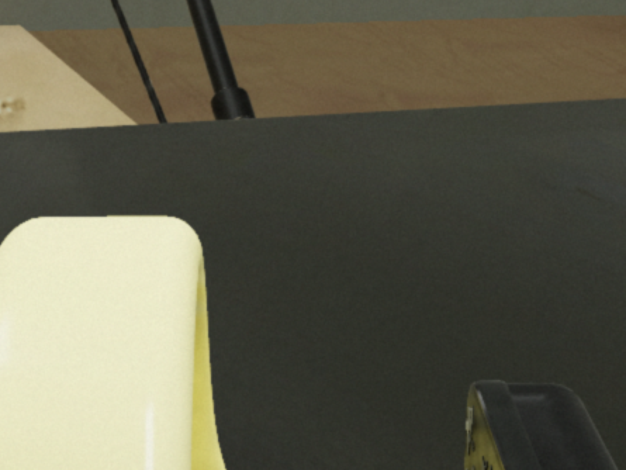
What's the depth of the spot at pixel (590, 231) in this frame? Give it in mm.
Roughly 400 millimetres
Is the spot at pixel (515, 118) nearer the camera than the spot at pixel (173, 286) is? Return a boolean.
False
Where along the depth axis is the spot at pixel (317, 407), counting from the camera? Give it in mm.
Roughly 323 millimetres
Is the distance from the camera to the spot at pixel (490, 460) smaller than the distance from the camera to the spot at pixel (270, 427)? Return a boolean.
True
